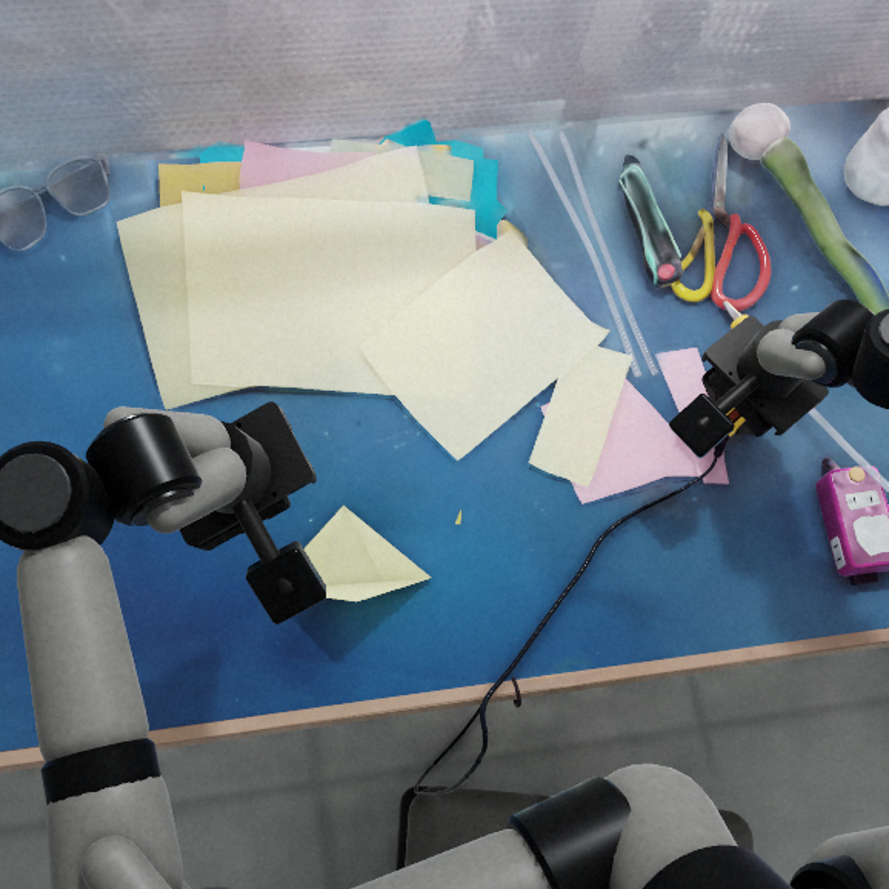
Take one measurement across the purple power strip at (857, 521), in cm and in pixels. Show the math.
Actual span ≈ 11.1 cm
Opposite edges: (844, 469), (874, 582)
Apparent span = sqrt((874 - 844)^2 + (582 - 469)^2) = 117 px
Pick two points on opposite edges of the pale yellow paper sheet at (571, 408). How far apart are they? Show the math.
Actual span ≈ 6.1 cm
Opposite edges: (550, 401), (610, 421)
Apparent span = sqrt((610 - 550)^2 + (421 - 401)^2) = 63 px
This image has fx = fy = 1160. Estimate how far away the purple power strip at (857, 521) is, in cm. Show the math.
Distance = focal length * actual span / apparent span = 1160 * 11.1 / 117 = 110.1 cm
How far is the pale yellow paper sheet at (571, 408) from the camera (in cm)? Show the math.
Distance = focal length * actual span / apparent span = 1160 * 6.1 / 63 = 112.3 cm
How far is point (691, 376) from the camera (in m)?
1.16
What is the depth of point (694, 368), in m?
1.16
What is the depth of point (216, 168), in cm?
118.6
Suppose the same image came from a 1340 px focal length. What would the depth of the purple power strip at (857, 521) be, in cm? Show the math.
Distance = focal length * actual span / apparent span = 1340 * 11.1 / 117 = 127.1 cm
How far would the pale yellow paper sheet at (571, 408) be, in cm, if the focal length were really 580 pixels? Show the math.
Distance = focal length * actual span / apparent span = 580 * 6.1 / 63 = 56.2 cm
